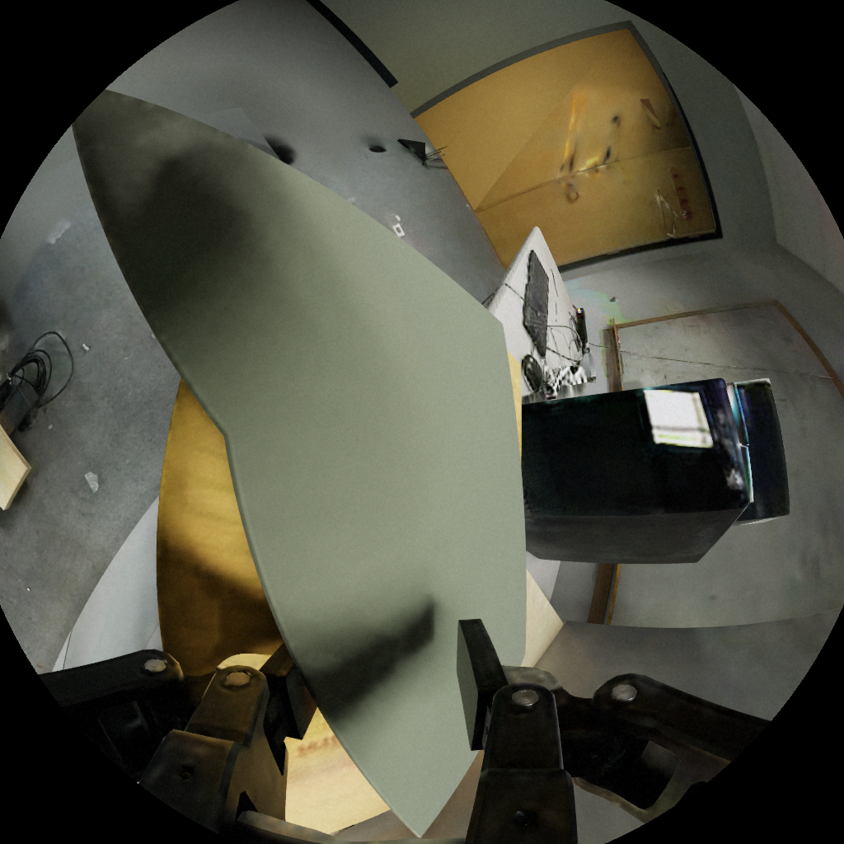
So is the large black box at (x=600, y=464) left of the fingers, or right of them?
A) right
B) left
A)
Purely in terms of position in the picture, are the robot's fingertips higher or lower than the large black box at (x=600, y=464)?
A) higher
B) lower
B)
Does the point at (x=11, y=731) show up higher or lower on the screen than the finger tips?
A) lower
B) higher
A)
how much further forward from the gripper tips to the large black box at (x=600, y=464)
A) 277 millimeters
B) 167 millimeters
A)
